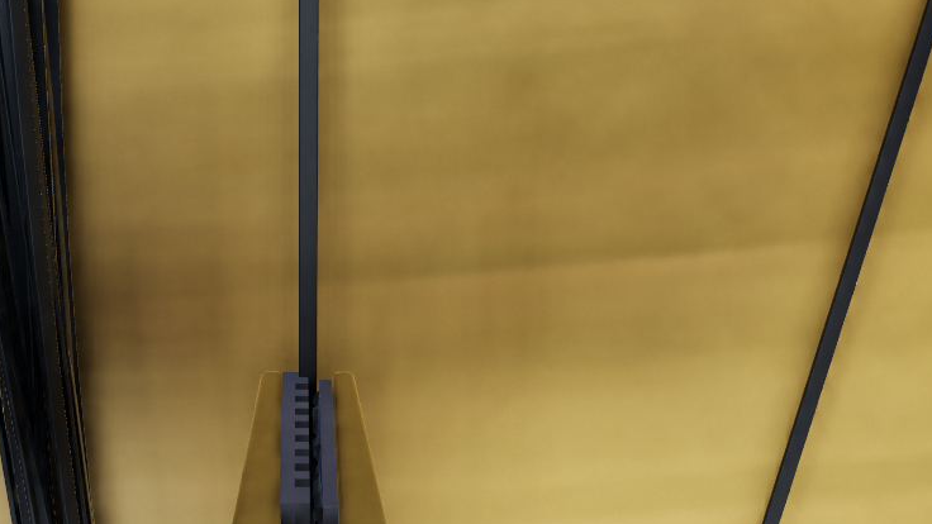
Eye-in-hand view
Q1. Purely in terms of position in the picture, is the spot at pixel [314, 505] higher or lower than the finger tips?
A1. In the picture, the spot at pixel [314, 505] appears lower than the finger tips.

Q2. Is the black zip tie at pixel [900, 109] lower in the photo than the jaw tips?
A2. No.

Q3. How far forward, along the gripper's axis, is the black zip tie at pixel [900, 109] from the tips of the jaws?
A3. 1.7 cm.

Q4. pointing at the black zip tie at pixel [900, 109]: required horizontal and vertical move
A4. 9.5 cm right and 5.0 cm up, then it's aligned.

